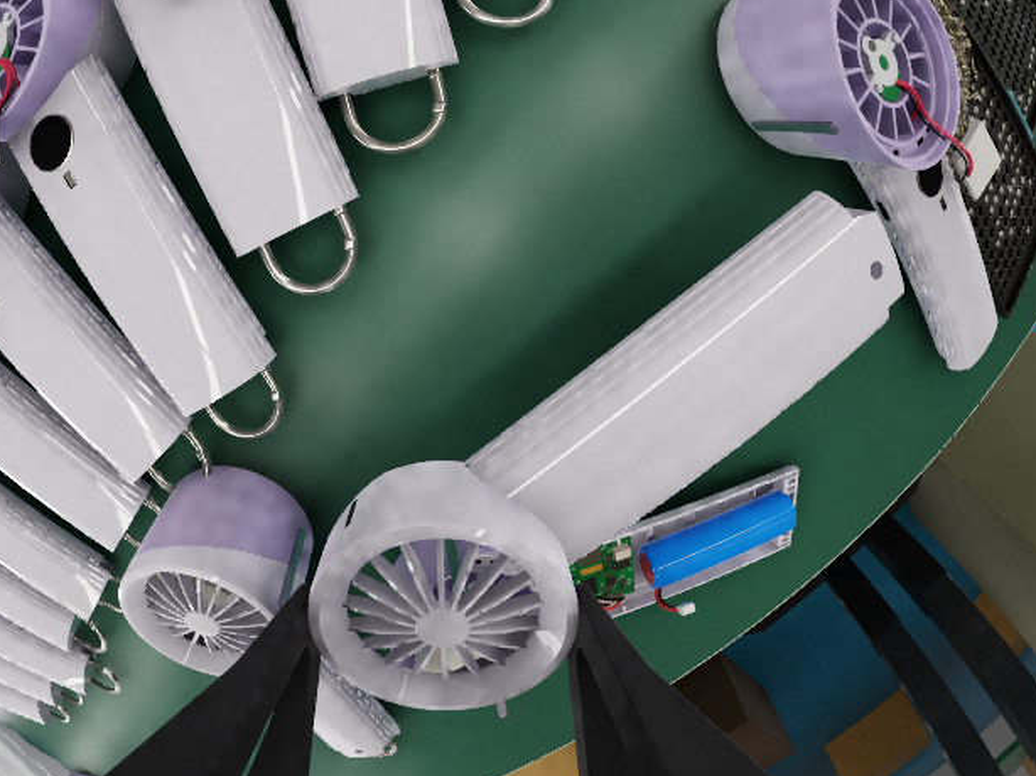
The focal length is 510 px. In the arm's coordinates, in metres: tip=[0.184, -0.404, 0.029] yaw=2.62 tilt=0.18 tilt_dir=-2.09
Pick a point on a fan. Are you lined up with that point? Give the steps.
Fan: pixel (878, 83)
Where the gripper would land: (446, 463)
Gap right in the picture ≈ 0.119 m
Gap up in the picture ≈ 0.142 m
Picture right, in the arm's axes = (cos(yaw), sin(yaw)) = (cos(2.62), sin(2.62)) = (-0.867, 0.498)
Picture up, in the arm's axes = (-sin(yaw), cos(yaw)) = (-0.498, -0.867)
Move = gap right × picture right + gap up × picture up = 0.119 × (-0.867, 0.498) + 0.142 × (-0.498, -0.867) = (-0.174, -0.064) m
New position = tip + move = (0.184, -0.404) + (-0.174, -0.064) = (0.010, -0.468) m
Distance to move = √((-0.174)² + (-0.064)²) = 0.185 m
Lined up (within 0.02 m)? 0.185 ≥ 0.02, so no
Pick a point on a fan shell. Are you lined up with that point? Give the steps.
Fan shell: pixel (228, 582)
Where the gripper would land: (446, 463)
Gap right in the picture ≈ -0.064 m
Gap up in the picture ≈ -0.009 m
Picture right, in the arm's axes = (cos(yaw), sin(yaw)) = (cos(2.62), sin(2.62)) = (-0.867, 0.498)
Picture up, in the arm's axes = (-sin(yaw), cos(yaw)) = (-0.498, -0.867)
Move = gap right × picture right + gap up × picture up = -0.064 × (-0.867, 0.498) + (-0.009) × (-0.498, -0.867) = (0.060, -0.024) m
New position = tip + move = (0.184, -0.404) + (0.060, -0.024) = (0.244, -0.428) m
Distance to move = √(0.060² + (-0.024)²) = 0.065 m
Lined up (within 0.02 m)? 0.065 ≥ 0.02, so no
